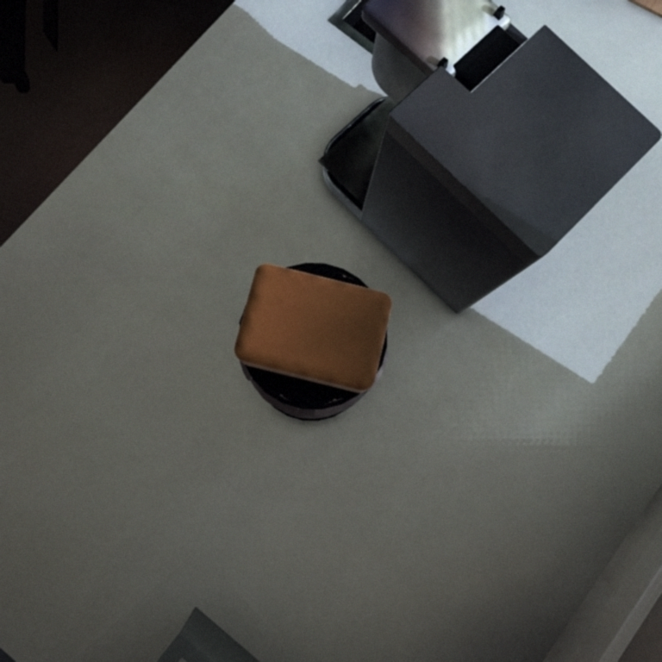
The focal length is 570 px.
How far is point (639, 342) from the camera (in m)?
0.917
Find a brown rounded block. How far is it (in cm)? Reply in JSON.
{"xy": [277, 327], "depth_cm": 54.9}
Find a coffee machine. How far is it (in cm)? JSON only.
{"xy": [482, 126], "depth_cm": 60.8}
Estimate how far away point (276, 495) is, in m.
0.857
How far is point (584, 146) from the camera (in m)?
0.609
